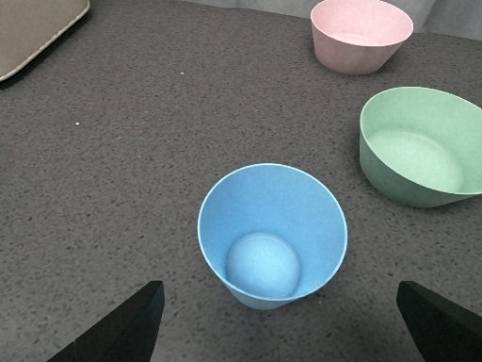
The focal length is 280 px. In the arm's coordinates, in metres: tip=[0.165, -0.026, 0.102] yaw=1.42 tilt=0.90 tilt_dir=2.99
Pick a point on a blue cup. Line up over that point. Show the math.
Blue cup: pixel (259, 211)
Spot straight below the gripper: (263, 327)
Error right in the picture ≈ -0.001 m
Error up in the picture ≈ 0.069 m
Picture right, in the arm's axes = (cos(yaw), sin(yaw)) = (cos(1.42), sin(1.42)) = (0.150, 0.989)
Picture up, in the arm's axes = (-sin(yaw), cos(yaw)) = (-0.989, 0.150)
Move = error right * picture right + error up * picture up = -0.001 * (0.150, 0.989) + 0.069 * (-0.989, 0.150) = (-0.068, 0.009) m
New position = tip + move = (0.165, -0.026) + (-0.068, 0.009) = (0.097, -0.017) m
Distance to move = sqrt((-0.068)^2 + 0.009^2) = 0.069 m
Lined up before moving (within 0.02 m)? 0.069 >= 0.02, so no
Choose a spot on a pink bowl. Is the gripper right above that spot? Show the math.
Pink bowl: pixel (363, 24)
Spot straight below the gripper: (263, 327)
Error right in the picture ≈ 0.148 m
Error up in the picture ≈ 0.354 m
Picture right, in the arm's axes = (cos(yaw), sin(yaw)) = (cos(1.42), sin(1.42)) = (0.150, 0.989)
Picture up, in the arm's axes = (-sin(yaw), cos(yaw)) = (-0.989, 0.150)
Move = error right * picture right + error up * picture up = 0.148 * (0.150, 0.989) + 0.354 * (-0.989, 0.150) = (-0.328, 0.199) m
New position = tip + move = (0.165, -0.026) + (-0.328, 0.199) = (-0.163, 0.173) m
Distance to move = sqrt((-0.328)^2 + 0.199^2) = 0.384 m
Lined up (within 0.02 m)? 0.384 >= 0.02, so no
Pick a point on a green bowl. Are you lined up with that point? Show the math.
Green bowl: pixel (426, 145)
Spot straight below the gripper: (263, 327)
Error right in the picture ≈ 0.165 m
Error up in the picture ≈ 0.156 m
Picture right, in the arm's axes = (cos(yaw), sin(yaw)) = (cos(1.42), sin(1.42)) = (0.150, 0.989)
Picture up, in the arm's axes = (-sin(yaw), cos(yaw)) = (-0.989, 0.150)
Move = error right * picture right + error up * picture up = 0.165 * (0.150, 0.989) + 0.156 * (-0.989, 0.150) = (-0.130, 0.187) m
New position = tip + move = (0.165, -0.026) + (-0.130, 0.187) = (0.035, 0.161) m
Distance to move = sqrt((-0.130)^2 + 0.187^2) = 0.228 m
Lined up (within 0.02 m)? 0.228 >= 0.02, so no
